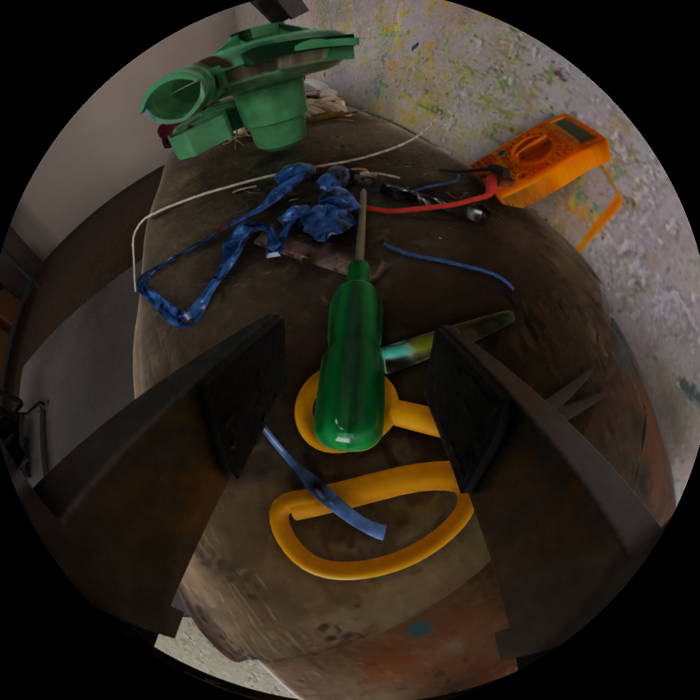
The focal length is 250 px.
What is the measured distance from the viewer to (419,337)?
4.05 inches

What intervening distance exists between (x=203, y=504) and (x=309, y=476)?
0.163ft

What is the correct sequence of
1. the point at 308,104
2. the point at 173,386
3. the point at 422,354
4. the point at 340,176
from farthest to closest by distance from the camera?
the point at 308,104, the point at 340,176, the point at 422,354, the point at 173,386

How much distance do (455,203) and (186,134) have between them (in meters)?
0.22

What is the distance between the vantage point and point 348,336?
82mm

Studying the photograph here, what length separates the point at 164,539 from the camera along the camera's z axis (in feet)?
0.07

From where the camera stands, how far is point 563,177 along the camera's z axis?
0.342 feet

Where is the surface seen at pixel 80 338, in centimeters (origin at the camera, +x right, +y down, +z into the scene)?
(-47.9, -2.1, 25.7)

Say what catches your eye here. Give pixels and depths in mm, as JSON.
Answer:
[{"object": "blue strip", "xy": [360, 522], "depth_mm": 69}, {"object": "crumpled blue tape", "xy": [331, 198], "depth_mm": 131}, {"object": "green handled screwdriver", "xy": [356, 415], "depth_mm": 67}, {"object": "yellow handled scissors", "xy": [389, 487], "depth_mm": 77}, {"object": "multimeter", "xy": [522, 160], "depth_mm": 124}, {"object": "green blower housing", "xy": [266, 101], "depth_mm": 127}]

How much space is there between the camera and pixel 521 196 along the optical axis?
0.13 m

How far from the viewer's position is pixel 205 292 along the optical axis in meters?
0.12

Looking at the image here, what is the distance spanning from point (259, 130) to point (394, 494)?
286 millimetres

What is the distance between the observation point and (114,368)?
0.24m

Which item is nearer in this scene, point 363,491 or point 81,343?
point 363,491

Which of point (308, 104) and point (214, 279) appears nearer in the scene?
point (214, 279)

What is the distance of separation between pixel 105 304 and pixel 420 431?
1.664 feet

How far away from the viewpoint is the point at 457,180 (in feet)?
0.56

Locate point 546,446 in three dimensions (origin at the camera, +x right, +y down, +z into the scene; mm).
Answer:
(26, 13, 24)
